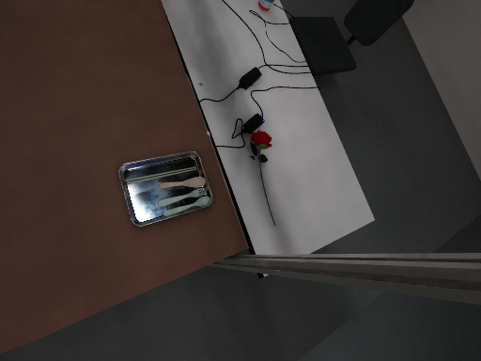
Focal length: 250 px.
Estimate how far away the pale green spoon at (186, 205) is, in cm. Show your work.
Actual size ≈ 15.3 cm
Opposite edges: (163, 214), (209, 198)
Size in the image = √((209 − 163)² + (214 − 198)²) = 49 px
Depth = focal length × actual size / size in the image = 250 × 15.3 / 49 = 78.1 cm
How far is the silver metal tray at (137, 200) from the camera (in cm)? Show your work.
Actual size ≈ 25.6 cm
Opposite edges: (125, 197), (205, 174)
Size in the image = √((205 − 125)² + (197 − 174)²) = 83 px
Depth = focal length × actual size / size in the image = 250 × 25.6 / 83 = 77.1 cm
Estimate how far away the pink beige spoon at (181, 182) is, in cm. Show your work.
Actual size ≈ 14.3 cm
Opposite edges: (160, 183), (205, 181)
Size in the image = √((205 − 160)² + (183 − 181)²) = 45 px
Depth = focal length × actual size / size in the image = 250 × 14.3 / 45 = 79.4 cm
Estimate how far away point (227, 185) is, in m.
0.890
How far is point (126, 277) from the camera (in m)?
0.698
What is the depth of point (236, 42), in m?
1.080
